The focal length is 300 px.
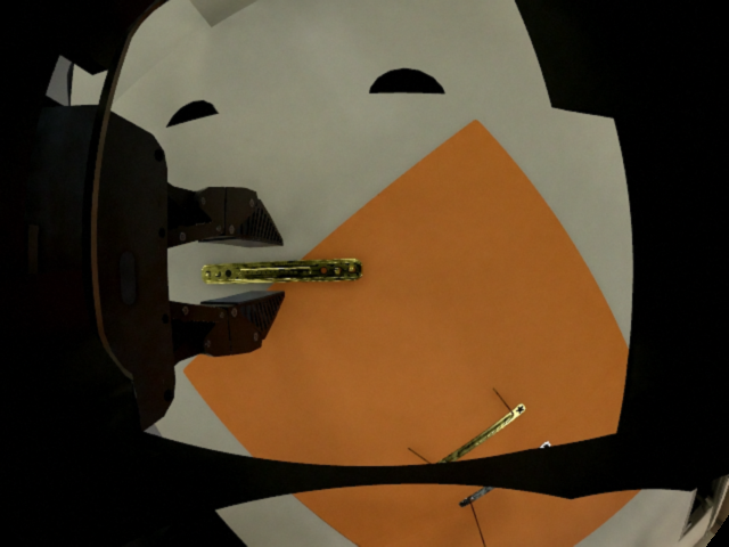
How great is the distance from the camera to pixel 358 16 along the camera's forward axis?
218 millimetres

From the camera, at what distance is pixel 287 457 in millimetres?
232

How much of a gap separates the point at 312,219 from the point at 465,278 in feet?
0.407

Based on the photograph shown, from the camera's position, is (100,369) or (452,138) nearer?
(100,369)

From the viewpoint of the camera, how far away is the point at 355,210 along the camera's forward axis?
8.79 inches

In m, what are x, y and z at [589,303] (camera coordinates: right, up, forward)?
(0.194, -0.026, 0.209)

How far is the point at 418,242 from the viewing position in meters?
0.219

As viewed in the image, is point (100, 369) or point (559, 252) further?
point (559, 252)

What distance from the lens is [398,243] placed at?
0.220 metres

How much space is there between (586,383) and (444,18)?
0.369 metres

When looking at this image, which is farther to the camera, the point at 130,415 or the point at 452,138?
the point at 452,138

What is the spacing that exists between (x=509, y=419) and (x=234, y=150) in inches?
12.98

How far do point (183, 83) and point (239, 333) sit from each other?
27.7cm

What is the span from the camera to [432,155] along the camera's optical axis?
0.711 ft

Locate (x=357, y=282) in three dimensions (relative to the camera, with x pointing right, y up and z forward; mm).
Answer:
(-5, -6, 223)

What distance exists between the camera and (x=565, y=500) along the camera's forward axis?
212 mm

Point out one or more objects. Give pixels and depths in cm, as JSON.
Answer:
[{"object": "gold metal bar", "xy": [281, 275], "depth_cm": 22.4}]

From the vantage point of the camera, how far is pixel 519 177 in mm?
212
